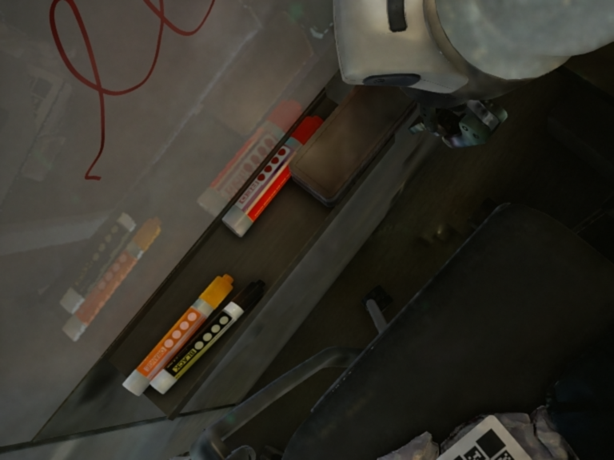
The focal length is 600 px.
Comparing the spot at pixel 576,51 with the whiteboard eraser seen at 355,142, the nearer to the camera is the spot at pixel 576,51.
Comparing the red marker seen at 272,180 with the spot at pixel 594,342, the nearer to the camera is the red marker seen at 272,180.
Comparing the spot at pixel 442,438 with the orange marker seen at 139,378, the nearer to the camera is the orange marker seen at 139,378.
